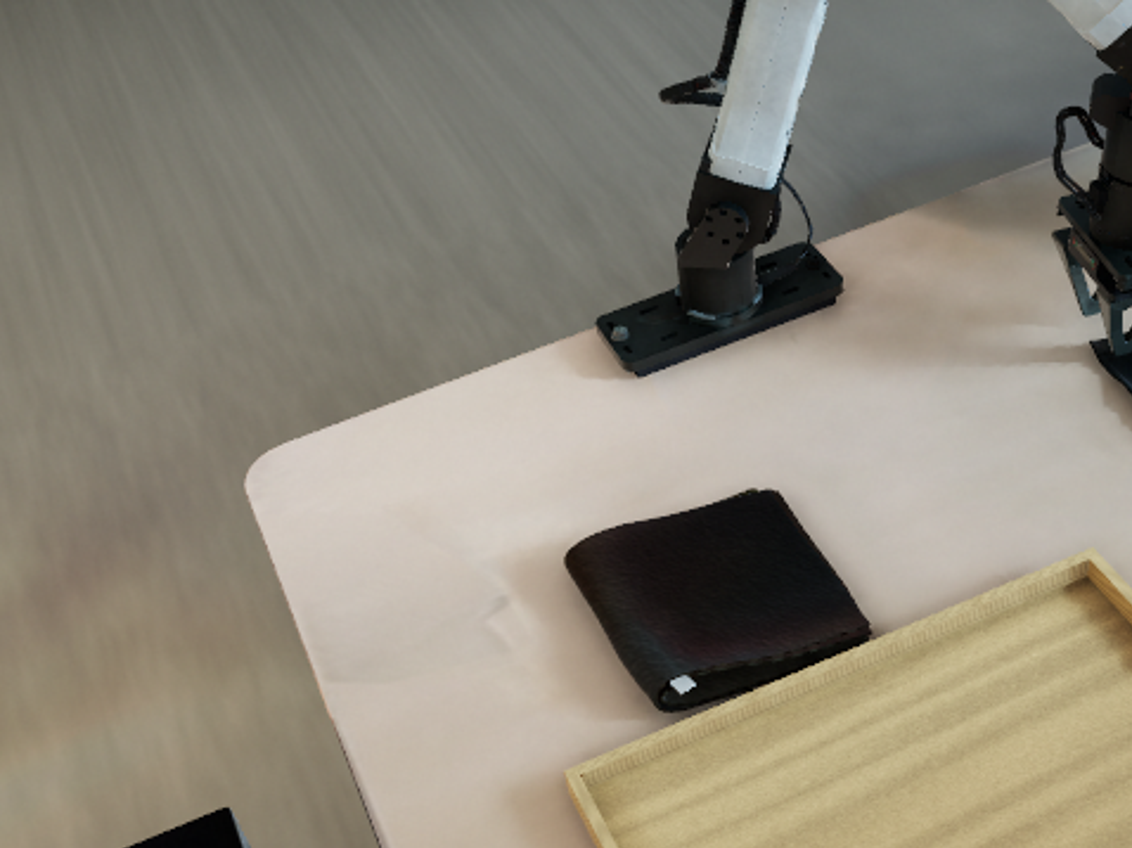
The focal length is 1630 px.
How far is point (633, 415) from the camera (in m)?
1.287
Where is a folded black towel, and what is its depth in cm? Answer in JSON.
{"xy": [723, 590], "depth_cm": 112.0}
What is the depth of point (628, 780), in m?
1.040
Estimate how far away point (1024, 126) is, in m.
2.767
